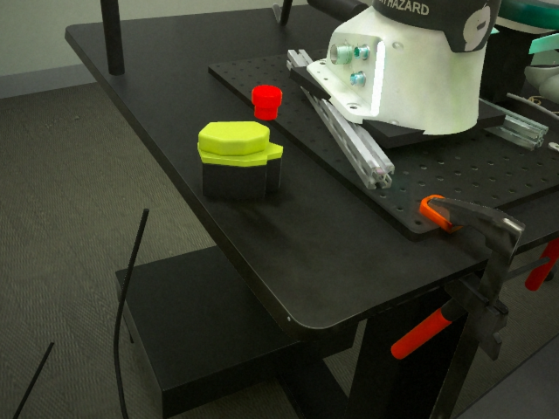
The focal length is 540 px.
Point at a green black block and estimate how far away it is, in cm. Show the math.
Pixel: (222, 147)
Edge pixels: (198, 160), (282, 160)
Span in pixels = 282 − 198 = 84 px
True span ≈ 7.9 cm
Depth = focal length × true span ÷ span in pixels = 540 × 7.9 ÷ 84 = 50.8 cm
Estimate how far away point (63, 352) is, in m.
1.281
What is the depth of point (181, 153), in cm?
58.5
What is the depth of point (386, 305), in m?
0.429
